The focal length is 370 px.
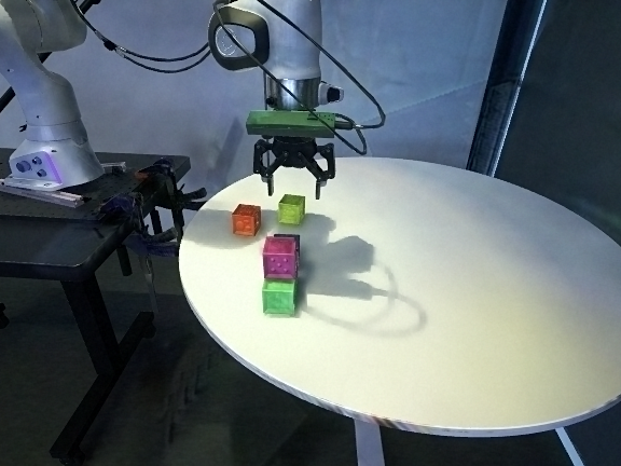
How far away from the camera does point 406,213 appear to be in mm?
962

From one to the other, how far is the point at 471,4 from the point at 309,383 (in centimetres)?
160.6

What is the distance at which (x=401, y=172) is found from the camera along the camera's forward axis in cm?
120.5

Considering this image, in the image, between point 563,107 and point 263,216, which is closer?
point 263,216

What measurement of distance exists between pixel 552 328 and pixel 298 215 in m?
0.541

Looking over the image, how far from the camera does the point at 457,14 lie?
1500 mm

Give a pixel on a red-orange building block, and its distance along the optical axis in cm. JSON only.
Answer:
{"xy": [249, 215], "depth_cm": 83.0}

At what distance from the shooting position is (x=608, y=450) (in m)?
1.051

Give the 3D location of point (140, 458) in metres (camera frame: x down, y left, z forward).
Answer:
(0.703, 0.531, 1.123)

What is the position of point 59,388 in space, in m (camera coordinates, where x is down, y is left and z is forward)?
(0.575, 0.928, 1.320)

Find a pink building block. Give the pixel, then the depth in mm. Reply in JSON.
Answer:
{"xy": [283, 265], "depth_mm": 619}

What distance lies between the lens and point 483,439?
3.976 feet

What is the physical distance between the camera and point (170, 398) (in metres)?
1.301

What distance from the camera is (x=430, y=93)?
1.659m

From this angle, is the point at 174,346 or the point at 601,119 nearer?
the point at 601,119

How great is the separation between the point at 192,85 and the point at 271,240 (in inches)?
53.22

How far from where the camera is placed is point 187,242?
82.1 centimetres

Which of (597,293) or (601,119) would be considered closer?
(597,293)

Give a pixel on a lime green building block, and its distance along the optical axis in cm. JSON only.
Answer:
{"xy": [294, 210], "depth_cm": 88.3}

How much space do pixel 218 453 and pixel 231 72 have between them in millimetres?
1513
